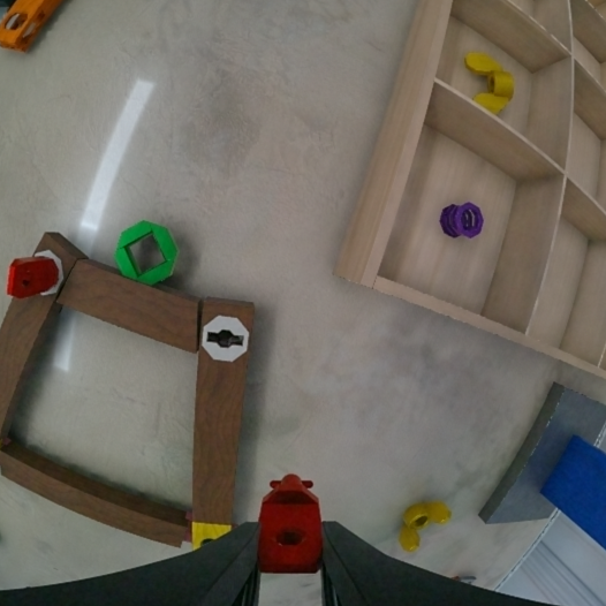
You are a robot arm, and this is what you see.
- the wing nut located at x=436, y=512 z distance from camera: 9.0 inches
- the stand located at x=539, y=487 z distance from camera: 10.1 inches
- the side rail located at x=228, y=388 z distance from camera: 6.9 inches
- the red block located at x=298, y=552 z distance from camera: 2.7 inches
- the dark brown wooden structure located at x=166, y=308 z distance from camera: 6.4 inches
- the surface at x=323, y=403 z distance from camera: 8.4 inches
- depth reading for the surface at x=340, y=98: 7.1 inches
